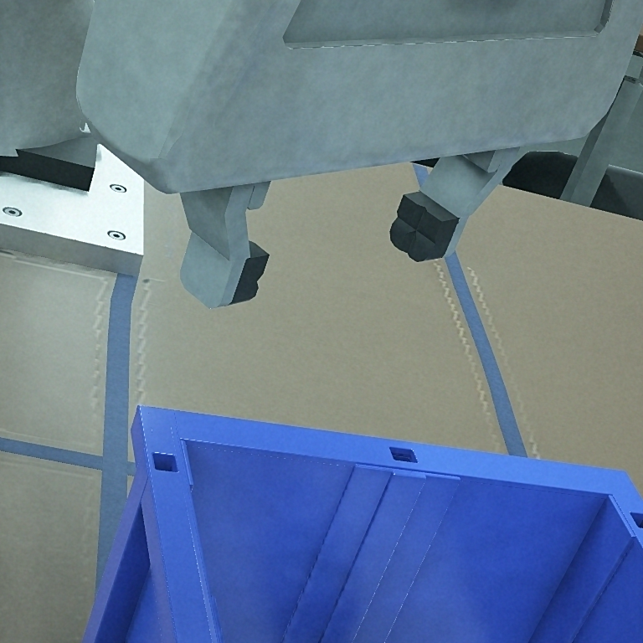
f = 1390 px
Does the gap between the lens and the spot at 566,295 exceed 2200 mm?
=> no
What is the depth value of the spot at 244,322? In millimeters, please.
=> 860
Between the spot at 604,288 and the spot at 172,368, which is at greater depth?
=> spot at 604,288
Which object lies further away from the lens, the spot at 114,396 or the spot at 101,185?
=> spot at 101,185
How far does the spot at 352,198 lie from the point of view of this shot? In millimeters, please.
=> 1070
